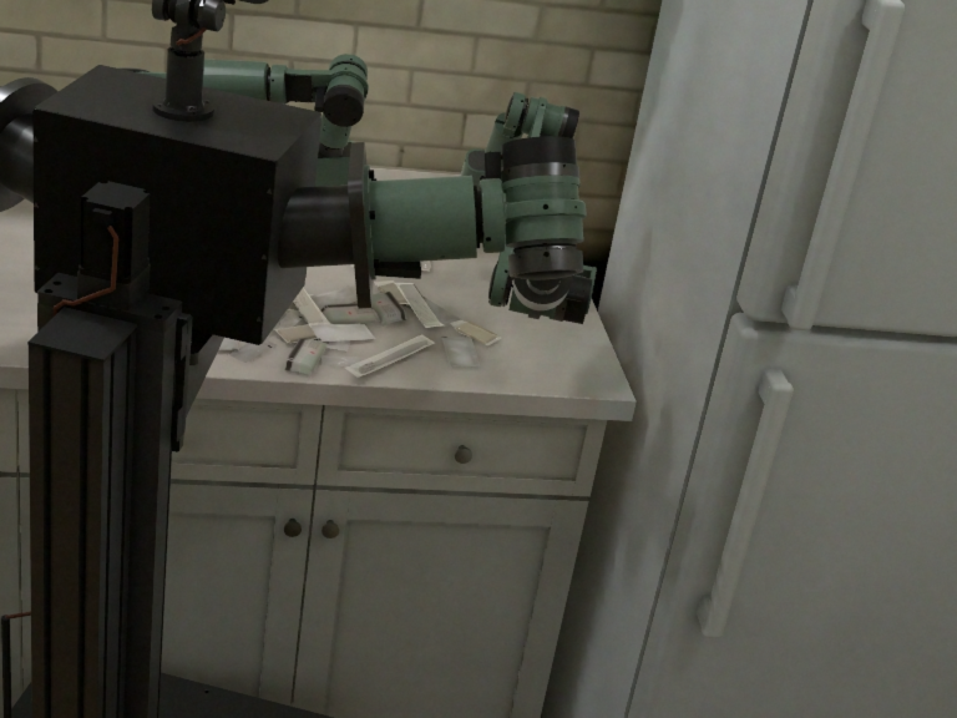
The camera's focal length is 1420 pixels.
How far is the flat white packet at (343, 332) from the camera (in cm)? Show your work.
Real size: about 9.1 cm
Opposite edges: (314, 332), (370, 332)
Size in pixels = 370 - 314 = 56 px
Distance = focal length * real size / size in pixels = 1420 * 9.1 / 56 = 230.8 cm
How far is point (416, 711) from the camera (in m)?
2.525
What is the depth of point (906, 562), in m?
2.051
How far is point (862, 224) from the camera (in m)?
1.771
